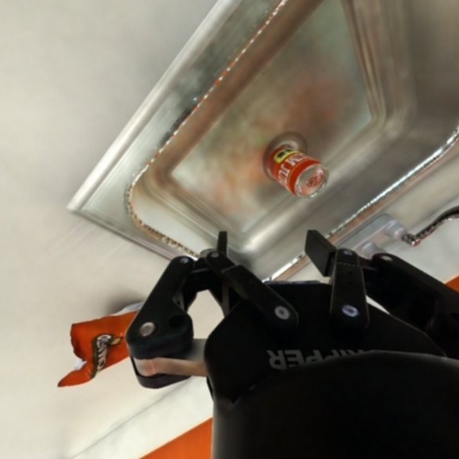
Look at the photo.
Does the end effector need a leftward or rightward shift to align with the orange chip bag at pixel <105, 343>?
left

In the gripper's own frame, what's the up/down move from the current aim to the orange chip bag at pixel <105, 343>? Roughly is fine. Don't use digits.
nineteen centimetres down

Distance the end effector must still advance to come level with the red can at pixel <306, 184>? Roughly is fine. Don't use digits.
thirteen centimetres

what's the forward distance to the orange chip bag at pixel <105, 343> from the fingertips along the gripper's axis
Roughly is fine. Don't use digits.
four centimetres

